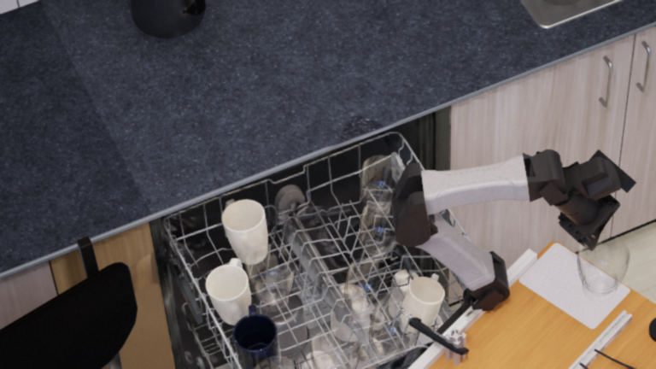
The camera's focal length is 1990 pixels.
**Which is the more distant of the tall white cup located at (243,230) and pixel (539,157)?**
tall white cup located at (243,230)

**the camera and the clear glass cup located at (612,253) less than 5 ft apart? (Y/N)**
N

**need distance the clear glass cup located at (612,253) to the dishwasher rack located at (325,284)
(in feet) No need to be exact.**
2

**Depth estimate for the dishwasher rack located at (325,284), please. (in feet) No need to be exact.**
13

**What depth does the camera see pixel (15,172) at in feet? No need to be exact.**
13

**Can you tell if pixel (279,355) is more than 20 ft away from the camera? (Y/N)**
N

